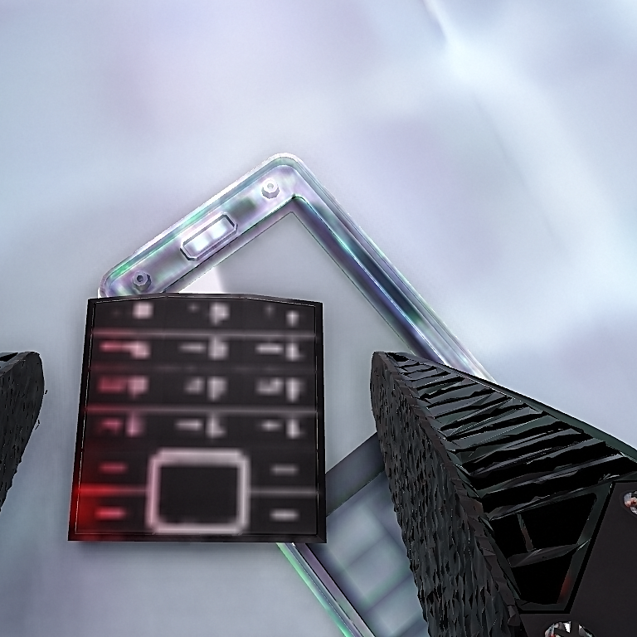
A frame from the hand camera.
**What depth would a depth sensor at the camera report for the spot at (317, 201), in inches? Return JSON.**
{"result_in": 6.3}

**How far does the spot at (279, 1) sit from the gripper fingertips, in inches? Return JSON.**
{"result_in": 3.8}

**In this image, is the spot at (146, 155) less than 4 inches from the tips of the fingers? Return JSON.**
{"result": true}

